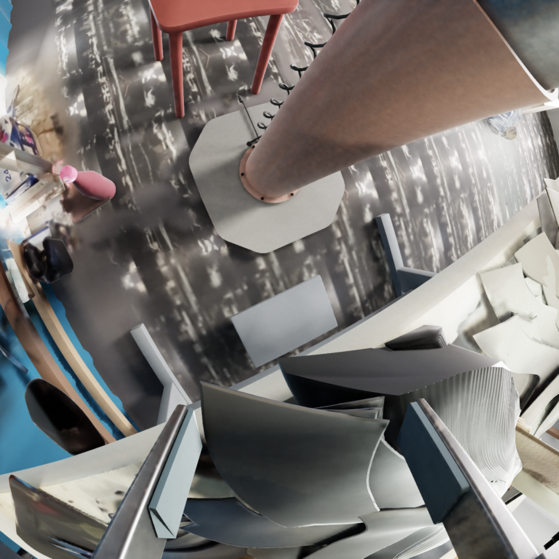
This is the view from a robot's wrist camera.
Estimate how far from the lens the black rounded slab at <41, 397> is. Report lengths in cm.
16.3 cm
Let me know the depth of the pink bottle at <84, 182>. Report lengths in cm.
52.7 cm
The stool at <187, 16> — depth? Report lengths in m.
0.319 m
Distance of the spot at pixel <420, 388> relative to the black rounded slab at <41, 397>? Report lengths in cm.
28.8 cm
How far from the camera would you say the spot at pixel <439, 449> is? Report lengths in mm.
61 mm
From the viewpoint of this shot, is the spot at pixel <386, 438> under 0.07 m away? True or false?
false
